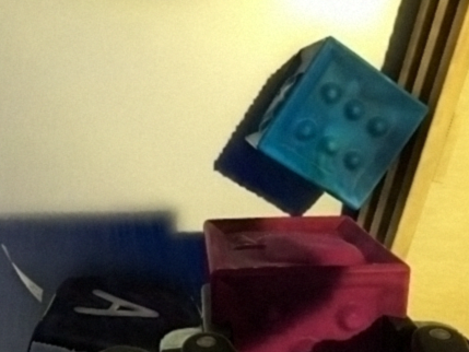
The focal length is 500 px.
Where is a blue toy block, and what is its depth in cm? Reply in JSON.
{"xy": [337, 149], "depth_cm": 22.0}
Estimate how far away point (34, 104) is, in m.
0.262
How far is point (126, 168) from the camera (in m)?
0.272
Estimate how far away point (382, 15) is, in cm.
25.3
